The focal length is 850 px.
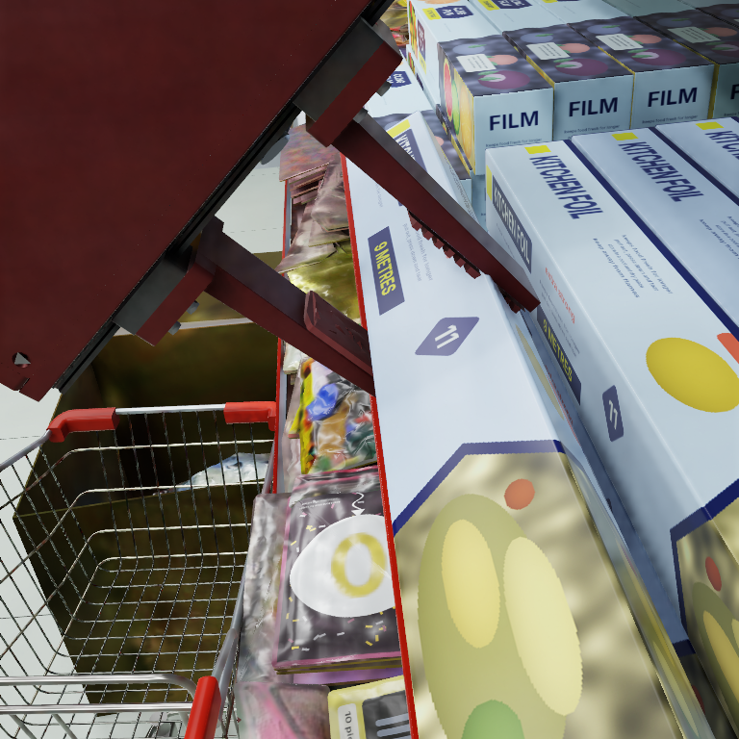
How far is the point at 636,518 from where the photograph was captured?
0.738 ft

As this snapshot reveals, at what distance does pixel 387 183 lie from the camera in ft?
0.69

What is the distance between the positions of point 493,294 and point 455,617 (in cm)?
9.7

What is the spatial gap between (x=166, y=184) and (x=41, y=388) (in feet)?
0.22

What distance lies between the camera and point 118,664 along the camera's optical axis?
1429 mm

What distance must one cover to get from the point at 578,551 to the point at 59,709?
51.5 centimetres

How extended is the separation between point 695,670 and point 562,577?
78 millimetres

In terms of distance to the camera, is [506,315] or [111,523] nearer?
[506,315]

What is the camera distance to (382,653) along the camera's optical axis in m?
0.60

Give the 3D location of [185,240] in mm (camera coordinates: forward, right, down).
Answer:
(214, -46, -32)

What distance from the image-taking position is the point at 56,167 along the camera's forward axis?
19.3cm

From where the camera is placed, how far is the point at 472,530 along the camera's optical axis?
0.519 ft

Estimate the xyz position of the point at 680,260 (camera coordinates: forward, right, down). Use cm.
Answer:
(27.9, 10.2, -3.6)

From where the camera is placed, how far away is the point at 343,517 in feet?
2.39

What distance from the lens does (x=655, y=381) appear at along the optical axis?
21.9 centimetres

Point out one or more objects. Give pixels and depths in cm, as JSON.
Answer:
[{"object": "shopping cart", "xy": [201, 727], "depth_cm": 45.7}]

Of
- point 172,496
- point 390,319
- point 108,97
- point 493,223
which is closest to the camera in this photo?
point 108,97

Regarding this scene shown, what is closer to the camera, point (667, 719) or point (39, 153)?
point (667, 719)
